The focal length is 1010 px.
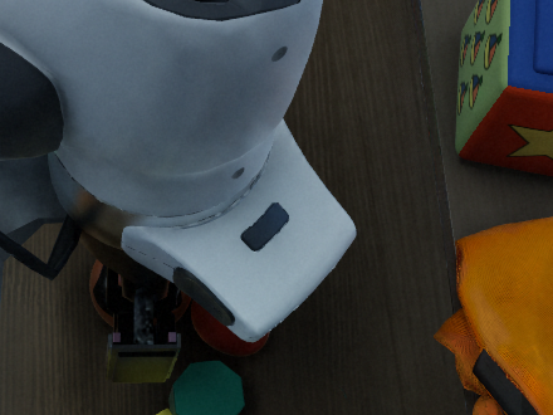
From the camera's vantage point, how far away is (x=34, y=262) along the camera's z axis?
0.39 meters

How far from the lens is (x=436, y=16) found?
0.55 metres

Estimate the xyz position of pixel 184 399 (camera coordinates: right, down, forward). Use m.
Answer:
(-0.049, 0.103, 0.542)

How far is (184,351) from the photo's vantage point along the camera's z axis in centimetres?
59.2

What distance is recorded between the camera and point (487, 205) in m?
0.51

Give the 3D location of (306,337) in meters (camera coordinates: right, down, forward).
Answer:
(0.018, 0.078, 0.607)

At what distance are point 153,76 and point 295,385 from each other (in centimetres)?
35.2

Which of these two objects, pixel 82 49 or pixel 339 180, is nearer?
pixel 82 49

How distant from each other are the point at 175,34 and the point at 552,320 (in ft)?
0.91

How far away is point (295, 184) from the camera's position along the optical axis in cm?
40.1

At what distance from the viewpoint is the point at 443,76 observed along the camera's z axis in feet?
1.76

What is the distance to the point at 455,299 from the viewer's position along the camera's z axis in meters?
0.50

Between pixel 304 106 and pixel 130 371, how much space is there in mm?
242

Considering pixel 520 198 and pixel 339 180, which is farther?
pixel 339 180

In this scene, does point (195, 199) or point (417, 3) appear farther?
point (417, 3)

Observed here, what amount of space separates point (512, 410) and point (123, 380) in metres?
0.19

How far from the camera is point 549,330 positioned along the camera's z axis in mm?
469
